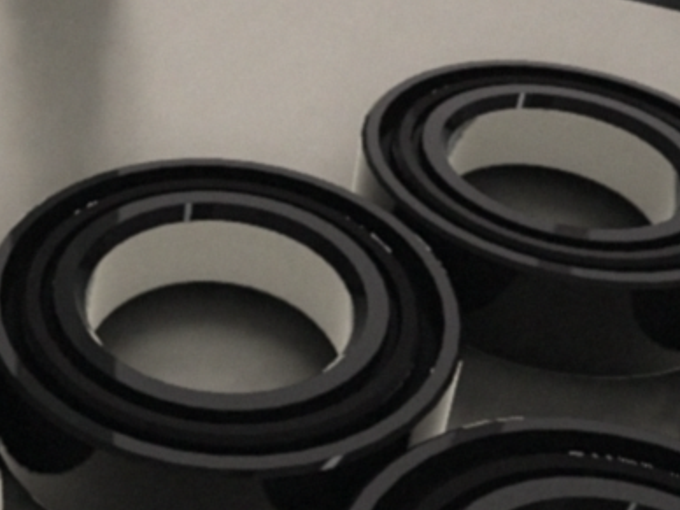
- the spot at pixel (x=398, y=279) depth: 18.8 cm.
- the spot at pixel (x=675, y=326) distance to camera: 20.2 cm.
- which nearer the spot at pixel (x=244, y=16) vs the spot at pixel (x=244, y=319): The spot at pixel (x=244, y=319).
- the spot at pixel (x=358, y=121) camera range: 26.3 cm.
